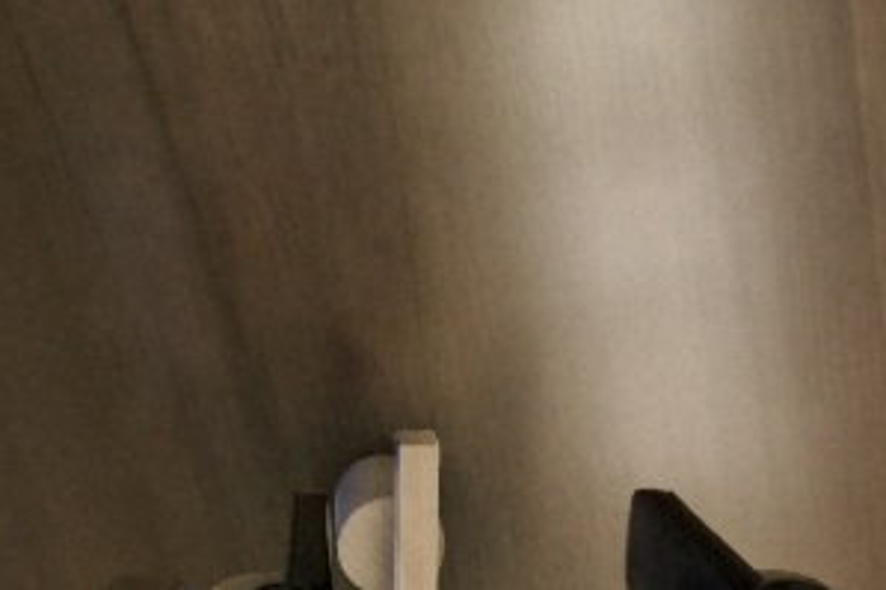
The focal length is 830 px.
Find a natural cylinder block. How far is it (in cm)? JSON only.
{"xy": [368, 499], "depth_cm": 21.8}
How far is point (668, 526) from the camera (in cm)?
14.5
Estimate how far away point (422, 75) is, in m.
0.224
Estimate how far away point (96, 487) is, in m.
0.248
